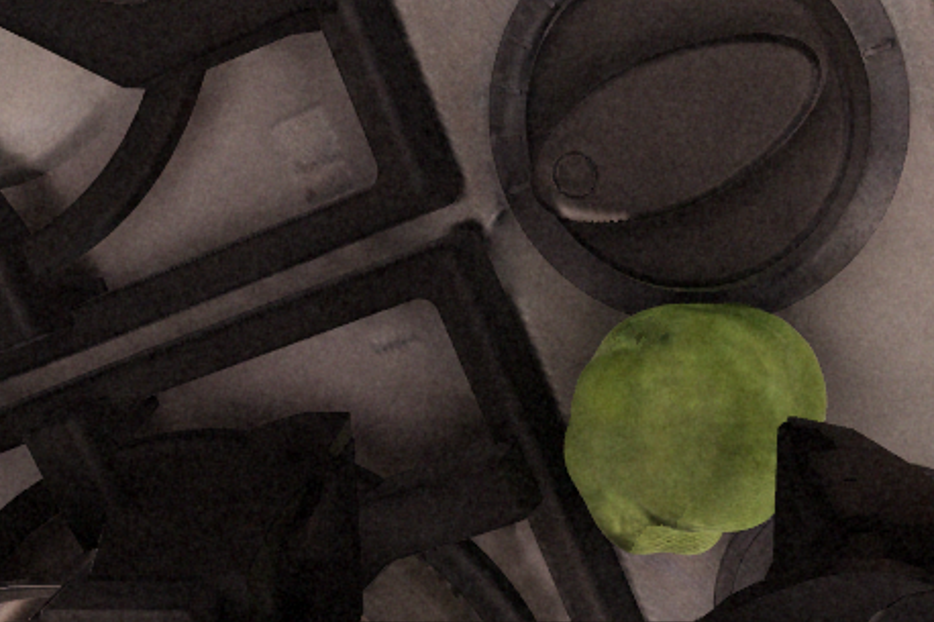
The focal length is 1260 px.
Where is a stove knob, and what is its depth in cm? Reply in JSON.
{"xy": [657, 156], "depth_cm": 15.7}
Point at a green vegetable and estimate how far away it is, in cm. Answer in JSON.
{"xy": [669, 392], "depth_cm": 15.5}
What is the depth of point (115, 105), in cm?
19.2
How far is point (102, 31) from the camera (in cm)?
17.0
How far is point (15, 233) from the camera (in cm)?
18.7
